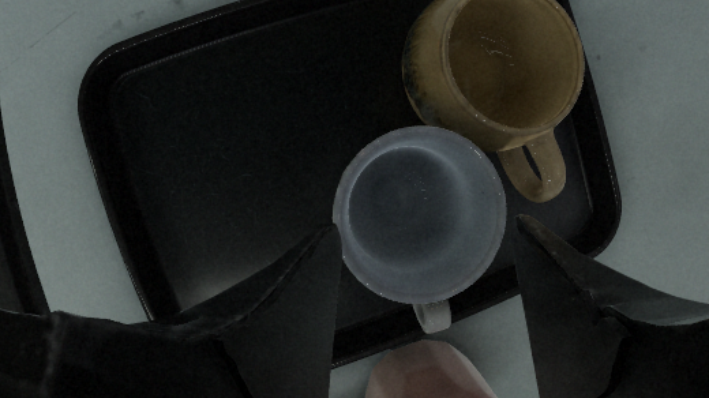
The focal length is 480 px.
Are you pointing at the tan round mug at 518,34 closely enough that the miss is under 5 cm? True or false? Answer: False
Are you pointing at the grey mug at 420,201 closely enough that the miss is under 5 cm? True or false? Answer: False
Are you pointing at the spot at pixel 421,297 closely enough that the miss is under 5 cm? True or false? Answer: False
Where does the spot at pixel 254,74 sit laterally compared with the fingertips? Use a full sentence. Answer: For the fingers to line up with the spot at pixel 254,74, the hand should shift 10.5 cm left.
Give the along-axis distance from the fingertip plane to the grey mug at 420,201. Use a full sentence. Answer: The fingertips would draw even with the grey mug at 420,201 after a forward move of 9.5 cm.
Looking down the gripper's axis, how far ahead of the tips is the tan round mug at 518,34? Use a full sentence. Answer: The along-axis distance from the fingertips to the tan round mug at 518,34 works out to 18.9 cm.
The spot at pixel 421,297: how far in front of the fingers, along the direction the hand points? Use a full sentence. Answer: Depth-wise, along the approach, the spot at pixel 421,297 lies in front of the fingers by 1.6 cm.
